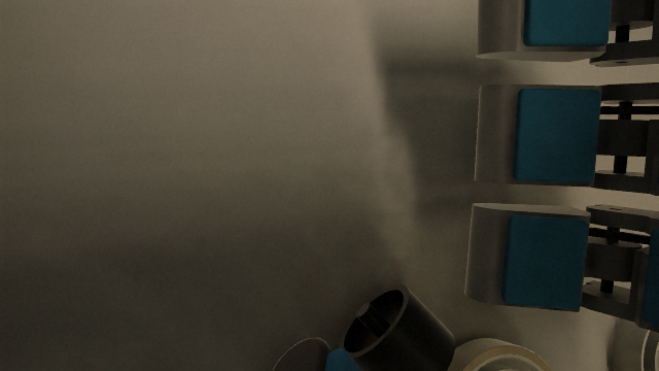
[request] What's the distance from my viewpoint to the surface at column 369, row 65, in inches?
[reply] 6.1in.
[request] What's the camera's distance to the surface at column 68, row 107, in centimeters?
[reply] 12.7cm.
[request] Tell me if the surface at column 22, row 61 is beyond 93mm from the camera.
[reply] Yes.
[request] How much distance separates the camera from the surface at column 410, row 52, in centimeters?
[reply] 15.9cm.
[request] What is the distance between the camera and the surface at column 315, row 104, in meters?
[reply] 0.147m.
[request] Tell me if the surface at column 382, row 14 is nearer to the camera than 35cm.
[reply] Yes.
